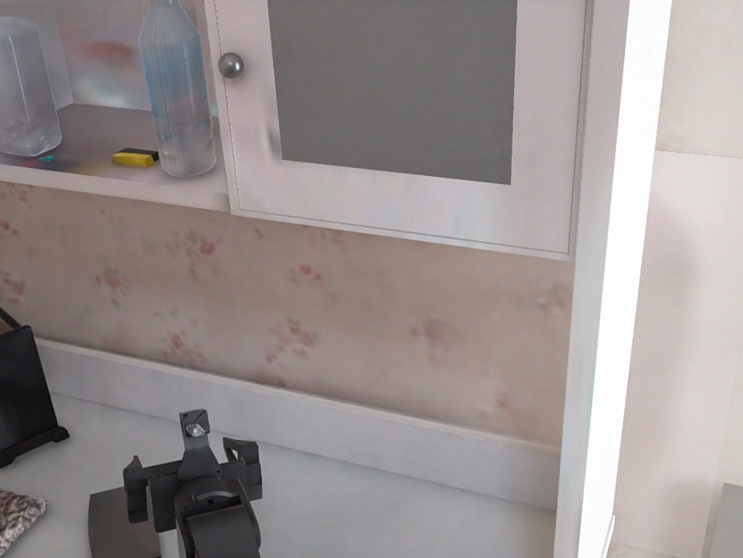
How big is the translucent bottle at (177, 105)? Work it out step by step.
True size ≈ 17.3 cm
Edges: (165, 7), (186, 176)
Size in pixels = √((186 - 165)² + (176 - 7)²) = 170 px
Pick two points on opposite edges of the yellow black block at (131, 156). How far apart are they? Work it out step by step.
True size ≈ 5.0 cm
Edges: (113, 155), (158, 159)
Size in pixels = √((158 - 113)² + (159 - 155)²) = 45 px
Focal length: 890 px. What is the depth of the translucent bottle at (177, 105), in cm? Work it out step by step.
Distance = focal length × true size / size in pixels = 890 × 17.3 / 170 = 90.6 cm
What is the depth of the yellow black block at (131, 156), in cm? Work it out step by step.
Distance = focal length × true size / size in pixels = 890 × 5.0 / 45 = 98.9 cm
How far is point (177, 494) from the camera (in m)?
0.939
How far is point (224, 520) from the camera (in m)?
0.874
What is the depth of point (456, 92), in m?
0.761
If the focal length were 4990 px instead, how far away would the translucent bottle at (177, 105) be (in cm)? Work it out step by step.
Distance = focal length × true size / size in pixels = 4990 × 17.3 / 170 = 507.8 cm
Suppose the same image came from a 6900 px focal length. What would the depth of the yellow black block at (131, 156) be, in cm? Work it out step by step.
Distance = focal length × true size / size in pixels = 6900 × 5.0 / 45 = 766.7 cm
